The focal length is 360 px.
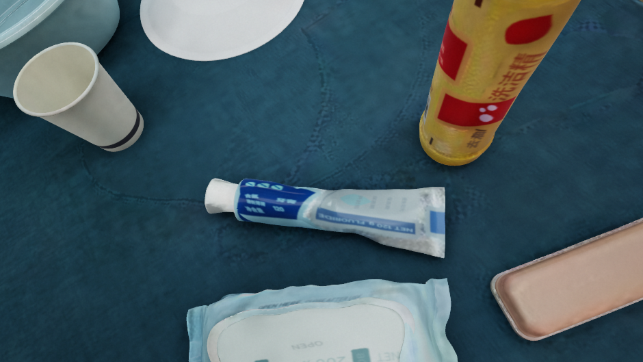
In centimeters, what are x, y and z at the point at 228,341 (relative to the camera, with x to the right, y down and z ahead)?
(-5.7, 9.8, 21.8)

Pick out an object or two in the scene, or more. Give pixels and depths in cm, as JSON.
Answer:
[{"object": "paper cup", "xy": [56, 92], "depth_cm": 33.8}, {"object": "yellow bottle", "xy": [490, 58], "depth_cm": 19.6}, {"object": "pink long case", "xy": [591, 272], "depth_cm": 25.4}]

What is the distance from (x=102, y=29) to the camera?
40.3cm

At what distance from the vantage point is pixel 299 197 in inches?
11.41

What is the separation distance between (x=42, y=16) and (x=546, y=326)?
47.3 cm

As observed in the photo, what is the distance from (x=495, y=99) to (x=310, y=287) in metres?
0.171

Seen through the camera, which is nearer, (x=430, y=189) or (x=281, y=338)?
(x=281, y=338)

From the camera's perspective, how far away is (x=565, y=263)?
258 mm

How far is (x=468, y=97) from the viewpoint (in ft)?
0.756

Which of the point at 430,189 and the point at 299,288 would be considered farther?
the point at 430,189

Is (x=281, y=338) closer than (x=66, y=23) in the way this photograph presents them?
Yes

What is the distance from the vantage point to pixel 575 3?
168mm

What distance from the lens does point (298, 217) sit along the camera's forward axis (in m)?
0.291

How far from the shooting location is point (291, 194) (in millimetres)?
292

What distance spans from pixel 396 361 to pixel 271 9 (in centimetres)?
37.1

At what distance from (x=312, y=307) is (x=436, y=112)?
0.538 feet

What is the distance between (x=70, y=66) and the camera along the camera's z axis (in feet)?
1.097

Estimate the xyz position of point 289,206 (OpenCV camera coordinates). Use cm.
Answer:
(-2.6, 2.1, 28.9)
